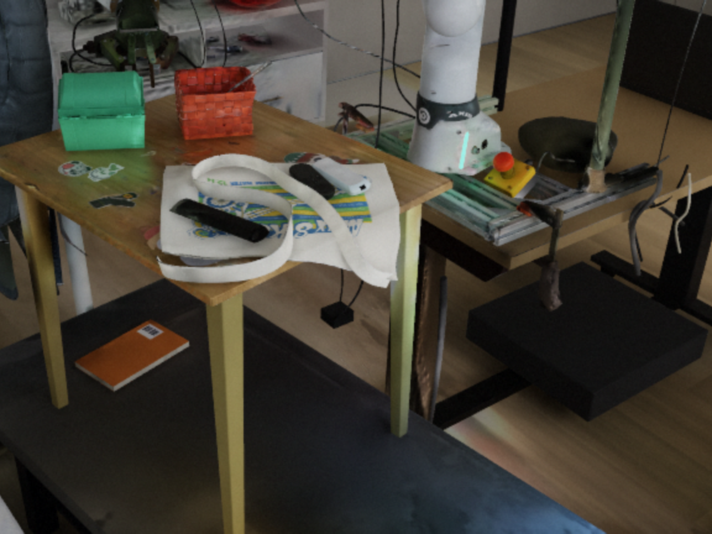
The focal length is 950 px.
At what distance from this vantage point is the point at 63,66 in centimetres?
336.0

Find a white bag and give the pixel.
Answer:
(265,195)

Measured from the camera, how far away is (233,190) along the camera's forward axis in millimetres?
1411

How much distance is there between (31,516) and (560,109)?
1.565m

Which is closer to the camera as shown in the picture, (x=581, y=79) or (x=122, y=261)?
(x=581, y=79)

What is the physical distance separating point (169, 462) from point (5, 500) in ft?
2.260

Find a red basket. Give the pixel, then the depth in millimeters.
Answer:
[214, 105], 1585 millimeters

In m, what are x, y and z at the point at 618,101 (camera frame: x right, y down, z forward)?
(0.667, -0.419, 2.432)

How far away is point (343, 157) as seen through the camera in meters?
1.575

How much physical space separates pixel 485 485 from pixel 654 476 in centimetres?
83.3

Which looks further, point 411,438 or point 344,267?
point 411,438

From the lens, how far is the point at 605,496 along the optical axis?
2.269m

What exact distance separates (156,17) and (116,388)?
71.7 cm

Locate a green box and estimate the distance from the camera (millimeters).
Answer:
(99,118), 1530 millimeters

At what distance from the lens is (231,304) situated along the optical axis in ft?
4.187

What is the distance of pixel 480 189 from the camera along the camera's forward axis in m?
1.889

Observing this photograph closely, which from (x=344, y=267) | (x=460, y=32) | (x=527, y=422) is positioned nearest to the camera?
(x=344, y=267)

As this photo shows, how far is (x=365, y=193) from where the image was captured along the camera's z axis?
1442 millimetres

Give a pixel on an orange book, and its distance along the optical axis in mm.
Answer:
(116, 361), 1923 mm

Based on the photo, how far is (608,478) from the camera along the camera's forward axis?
2.320 m

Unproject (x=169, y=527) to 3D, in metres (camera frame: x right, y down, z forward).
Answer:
(-0.308, 0.431, 1.567)
